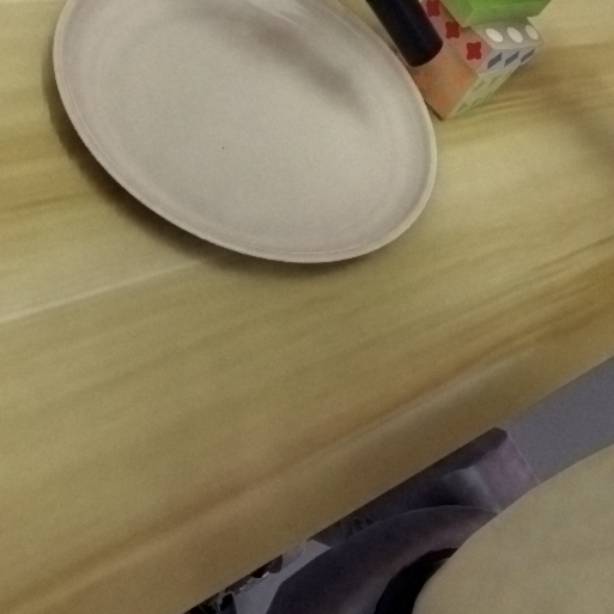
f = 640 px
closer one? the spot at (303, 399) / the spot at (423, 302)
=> the spot at (303, 399)
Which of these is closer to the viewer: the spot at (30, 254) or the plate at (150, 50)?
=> the spot at (30, 254)
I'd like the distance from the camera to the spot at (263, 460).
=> approximately 0.248 metres
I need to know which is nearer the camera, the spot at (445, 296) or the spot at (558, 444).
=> the spot at (445, 296)
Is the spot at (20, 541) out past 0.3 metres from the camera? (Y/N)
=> N
